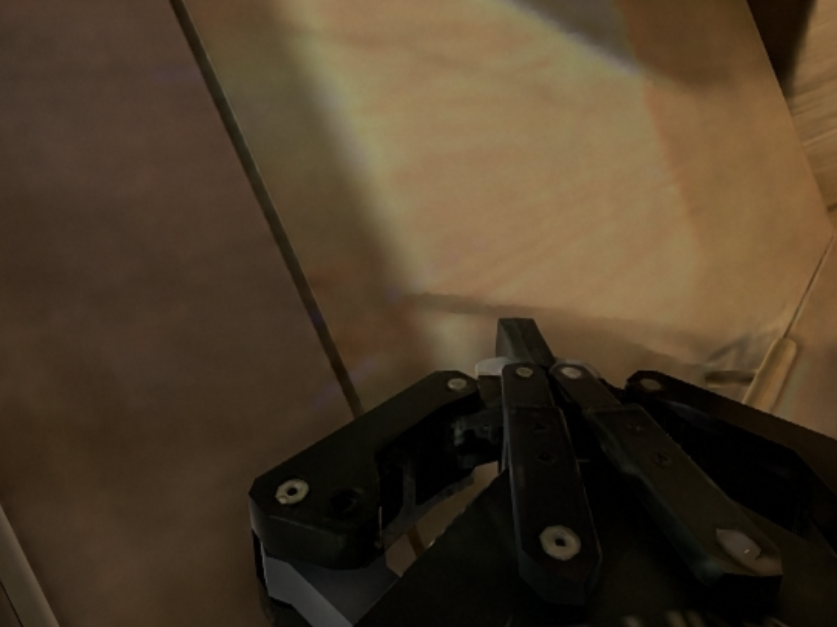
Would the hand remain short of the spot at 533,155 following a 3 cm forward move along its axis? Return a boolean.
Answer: True
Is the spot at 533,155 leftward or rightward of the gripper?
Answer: Right
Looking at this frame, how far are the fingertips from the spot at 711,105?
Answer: 33.2 cm
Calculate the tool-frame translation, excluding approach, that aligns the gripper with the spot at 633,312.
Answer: Right by 7.4 cm, down by 1.5 cm
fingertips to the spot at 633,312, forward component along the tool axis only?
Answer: 6.6 cm
